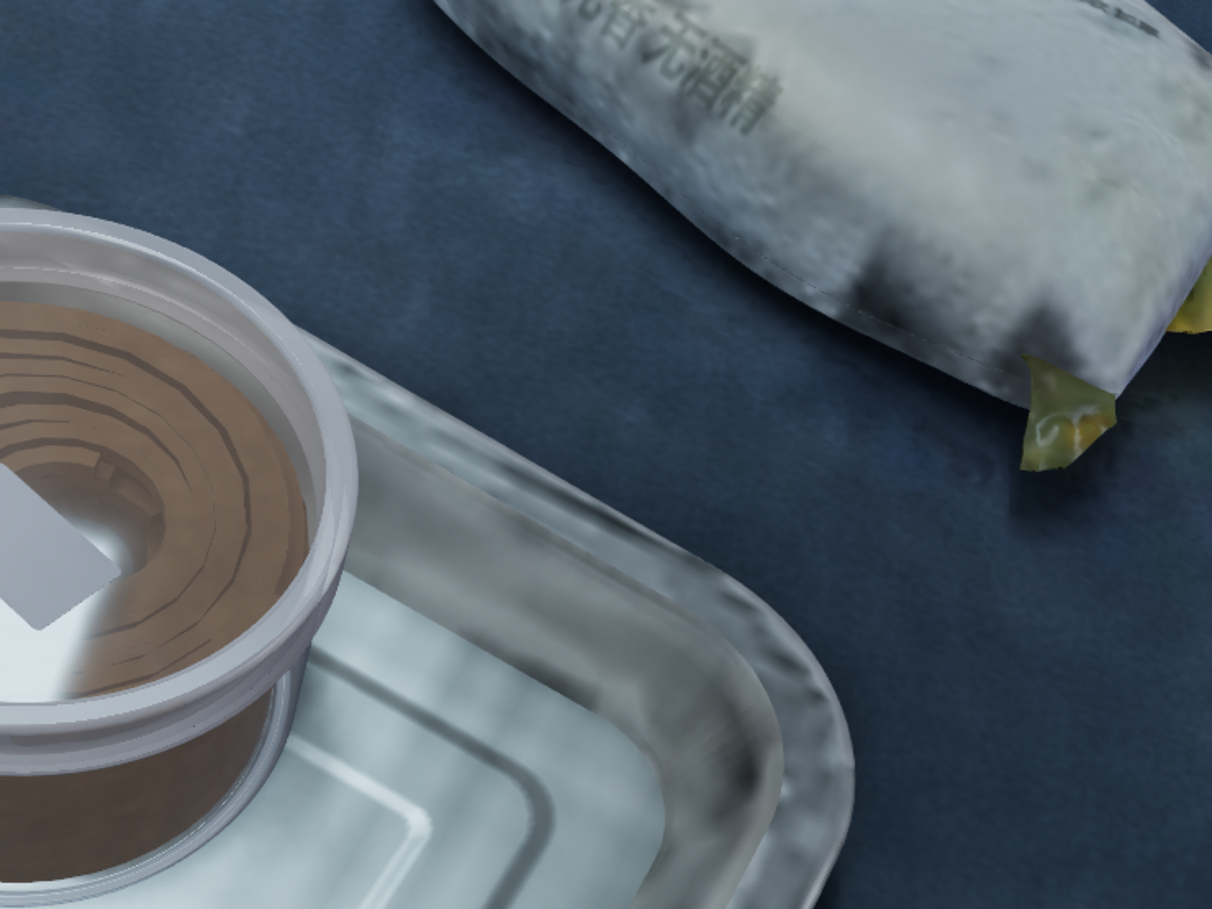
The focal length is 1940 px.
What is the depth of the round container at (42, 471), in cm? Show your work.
Physical size ≈ 9.2 cm
Edge pixels: (42, 209), (42, 905)
Size in pixels = 905 - 209 = 696 px
Depth = focal length * physical size / size in pixels = 1940 * 9.2 / 696 = 25.6 cm
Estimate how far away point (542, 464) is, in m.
0.33
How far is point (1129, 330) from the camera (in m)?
0.33
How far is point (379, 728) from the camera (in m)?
0.29
